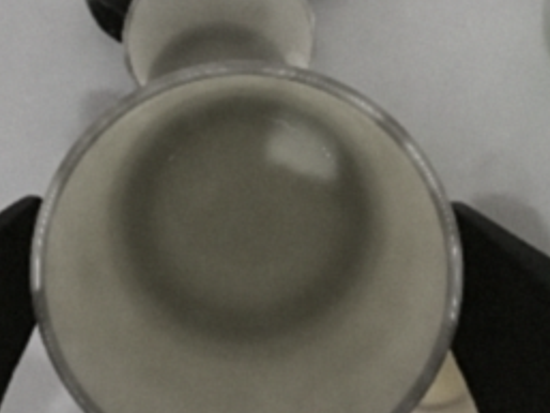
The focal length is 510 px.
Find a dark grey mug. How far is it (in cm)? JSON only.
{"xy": [324, 238], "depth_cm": 17.5}
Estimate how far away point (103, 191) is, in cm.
14.9
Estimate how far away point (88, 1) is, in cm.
24.6
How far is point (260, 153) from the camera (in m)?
0.174
